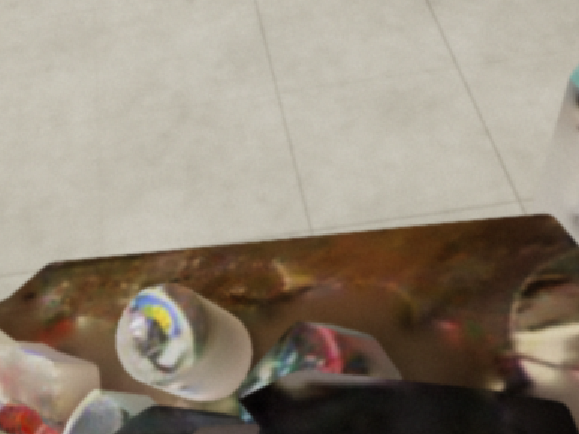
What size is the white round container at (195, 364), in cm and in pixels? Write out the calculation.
Real size ≈ 9.0 cm
Edges: (121, 317), (249, 369)
Size in the image = √((249 - 121)² + (369 - 317)²) = 138 px
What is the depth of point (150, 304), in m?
0.53
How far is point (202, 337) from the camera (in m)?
0.51
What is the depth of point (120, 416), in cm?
51.2
